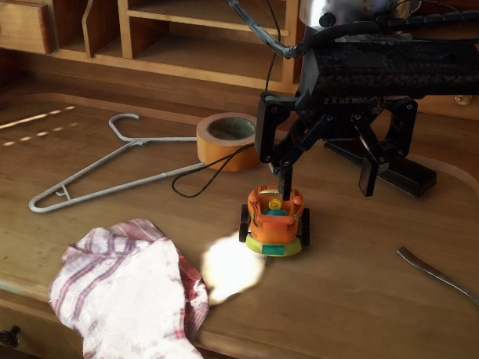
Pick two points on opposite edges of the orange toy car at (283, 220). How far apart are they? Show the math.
Physical size ≈ 9.8 cm
Endpoints: (240, 220), (310, 220)
Size in pixels = 310 − 240 = 70 px
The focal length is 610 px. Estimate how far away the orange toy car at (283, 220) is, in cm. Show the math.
Depth = focal length × physical size ÷ size in pixels = 610 × 9.8 ÷ 70 = 85.4 cm
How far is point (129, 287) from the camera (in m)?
0.729
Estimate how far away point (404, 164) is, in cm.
95.9
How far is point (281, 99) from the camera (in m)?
0.529
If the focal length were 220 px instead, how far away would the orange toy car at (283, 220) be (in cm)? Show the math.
Depth = focal length × physical size ÷ size in pixels = 220 × 9.8 ÷ 70 = 30.8 cm
